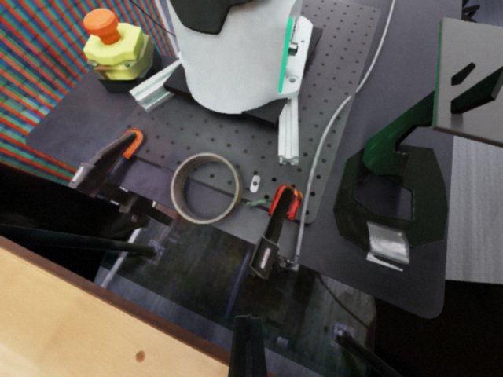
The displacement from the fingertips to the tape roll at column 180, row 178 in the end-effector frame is 8.6 centimetres left, 4.2 centimetres up and 16.3 centimetres forward.
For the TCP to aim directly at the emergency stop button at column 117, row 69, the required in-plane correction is 19.6 centimetres left and 19.3 centimetres up.
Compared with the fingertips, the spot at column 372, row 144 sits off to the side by 15.4 centimetres right.
